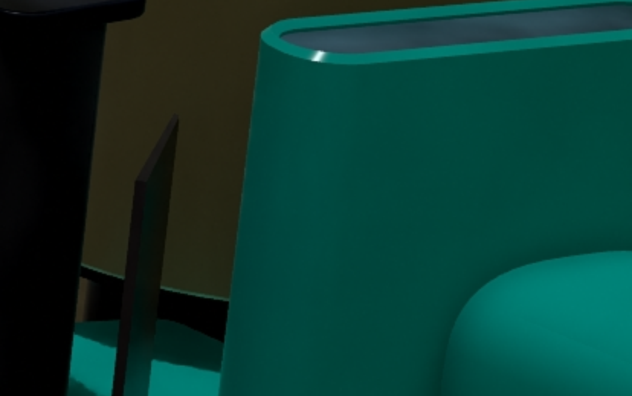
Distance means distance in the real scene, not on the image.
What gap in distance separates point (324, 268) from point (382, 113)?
0.068 feet

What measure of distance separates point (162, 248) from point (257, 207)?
14mm

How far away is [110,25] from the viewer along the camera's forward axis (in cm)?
61.9

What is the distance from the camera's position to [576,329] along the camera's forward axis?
57.4 cm

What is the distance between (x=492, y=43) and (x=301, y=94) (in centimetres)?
2.8

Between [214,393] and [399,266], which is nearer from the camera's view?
[399,266]

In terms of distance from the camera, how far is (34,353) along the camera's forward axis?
57.2 centimetres

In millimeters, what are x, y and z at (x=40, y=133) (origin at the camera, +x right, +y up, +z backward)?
(-34, 8, -561)

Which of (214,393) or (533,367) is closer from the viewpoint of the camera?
(533,367)

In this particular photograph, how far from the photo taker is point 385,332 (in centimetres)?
57.8

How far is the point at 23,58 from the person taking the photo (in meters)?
0.557

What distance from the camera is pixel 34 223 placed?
0.565 metres

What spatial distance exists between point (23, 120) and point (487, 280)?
6.6 centimetres

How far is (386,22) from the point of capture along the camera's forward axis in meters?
0.581

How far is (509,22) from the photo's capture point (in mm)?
589

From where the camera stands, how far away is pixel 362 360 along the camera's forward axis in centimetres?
57.7

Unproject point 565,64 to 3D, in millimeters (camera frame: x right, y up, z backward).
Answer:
(32, 17, -581)

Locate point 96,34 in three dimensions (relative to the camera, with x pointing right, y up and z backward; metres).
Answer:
(-0.027, 0.020, -0.565)

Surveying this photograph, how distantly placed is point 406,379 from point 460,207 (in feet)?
0.077

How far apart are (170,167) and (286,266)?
0.062 feet
